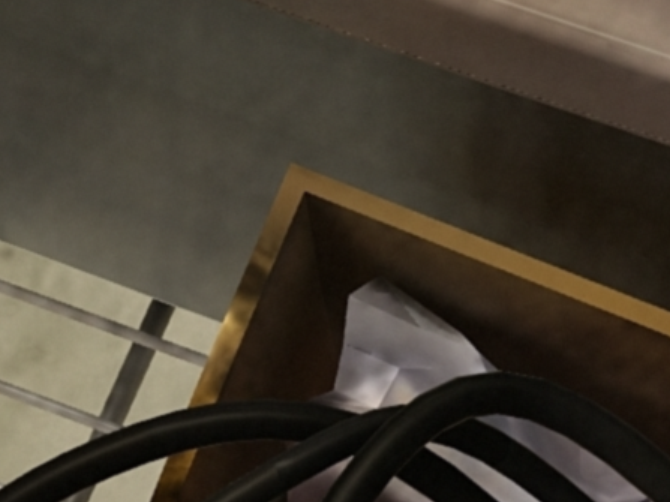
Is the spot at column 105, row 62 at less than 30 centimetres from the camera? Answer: No
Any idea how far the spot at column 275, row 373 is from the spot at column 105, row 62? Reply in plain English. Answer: Between the spot at column 275, row 373 and the spot at column 105, row 62, the distance is 6.8 centimetres.
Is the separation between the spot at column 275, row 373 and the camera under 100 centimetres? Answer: Yes
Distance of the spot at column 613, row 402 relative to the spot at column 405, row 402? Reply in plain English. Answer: From the spot at column 405, row 402 to the spot at column 613, row 402 it is 4.2 centimetres.
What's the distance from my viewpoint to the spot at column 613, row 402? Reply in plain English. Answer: The spot at column 613, row 402 is at a depth of 63.5 centimetres.
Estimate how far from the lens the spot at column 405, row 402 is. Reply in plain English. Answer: The distance from the camera to the spot at column 405, row 402 is 60.9 centimetres.
